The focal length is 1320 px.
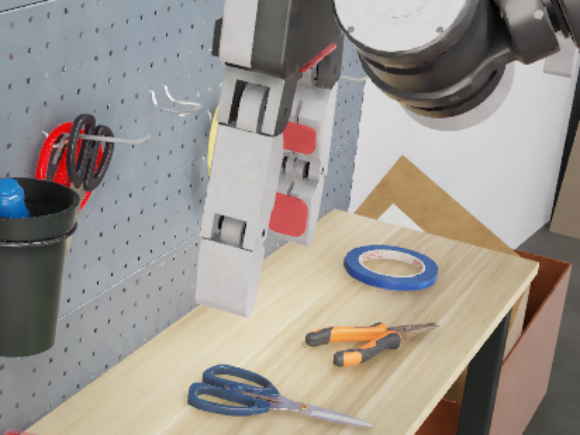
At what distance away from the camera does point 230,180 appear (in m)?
0.80

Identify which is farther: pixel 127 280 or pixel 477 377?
pixel 477 377

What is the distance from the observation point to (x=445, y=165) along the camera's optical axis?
285.3cm

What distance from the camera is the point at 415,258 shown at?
1659 mm

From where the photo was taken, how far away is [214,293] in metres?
0.83

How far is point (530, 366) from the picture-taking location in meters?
2.47

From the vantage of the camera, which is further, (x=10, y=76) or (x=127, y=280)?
(x=127, y=280)

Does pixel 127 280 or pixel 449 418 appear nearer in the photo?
pixel 127 280

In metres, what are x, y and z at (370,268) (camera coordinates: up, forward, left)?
(-0.063, 1.644, -0.101)

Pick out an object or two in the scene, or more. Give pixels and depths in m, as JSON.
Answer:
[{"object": "blue tape roll", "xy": [396, 252], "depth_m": 1.672}, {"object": "dark blue handled scissors", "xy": [320, 413], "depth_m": 1.277}, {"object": "black cup holder", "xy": [0, 320], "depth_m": 0.976}, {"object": "red handled scissors", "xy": [45, 145], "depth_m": 1.106}]

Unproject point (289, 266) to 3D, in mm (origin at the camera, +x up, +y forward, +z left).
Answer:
(-60, 1621, 1)

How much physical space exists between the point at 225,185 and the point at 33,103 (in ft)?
1.14

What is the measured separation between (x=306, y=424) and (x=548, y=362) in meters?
1.51

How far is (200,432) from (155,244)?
21.9cm

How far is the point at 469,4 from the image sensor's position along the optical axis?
660 millimetres

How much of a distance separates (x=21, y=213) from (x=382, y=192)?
161.5cm

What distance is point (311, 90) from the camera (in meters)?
0.89

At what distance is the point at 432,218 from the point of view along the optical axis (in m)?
2.45
